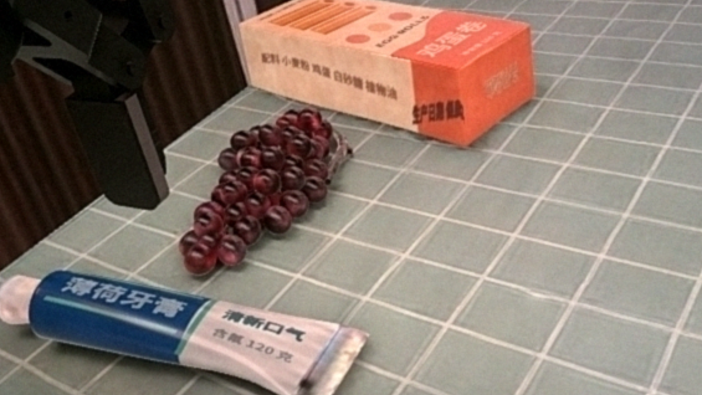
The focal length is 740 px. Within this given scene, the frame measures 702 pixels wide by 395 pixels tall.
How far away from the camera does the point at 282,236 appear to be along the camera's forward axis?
433 mm

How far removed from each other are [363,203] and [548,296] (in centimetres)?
13.7

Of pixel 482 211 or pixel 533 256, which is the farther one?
pixel 482 211

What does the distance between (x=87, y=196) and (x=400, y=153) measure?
40.7 cm

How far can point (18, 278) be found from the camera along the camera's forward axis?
0.388m

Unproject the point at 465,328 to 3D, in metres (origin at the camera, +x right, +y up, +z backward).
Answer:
(0.054, -0.062, -0.344)

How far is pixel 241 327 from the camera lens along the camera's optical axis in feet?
1.113

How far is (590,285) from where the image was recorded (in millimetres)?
355

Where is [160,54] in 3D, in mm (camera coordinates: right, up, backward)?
(-226, 170, -881)

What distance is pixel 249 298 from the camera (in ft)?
1.278

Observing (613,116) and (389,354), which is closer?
(389,354)

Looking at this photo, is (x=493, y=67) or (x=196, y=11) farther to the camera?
(x=196, y=11)

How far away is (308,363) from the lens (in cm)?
32.5

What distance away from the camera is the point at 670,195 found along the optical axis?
1.327 ft

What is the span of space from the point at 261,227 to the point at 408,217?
0.089 meters

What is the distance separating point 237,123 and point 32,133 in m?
0.238

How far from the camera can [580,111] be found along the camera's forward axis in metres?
0.499
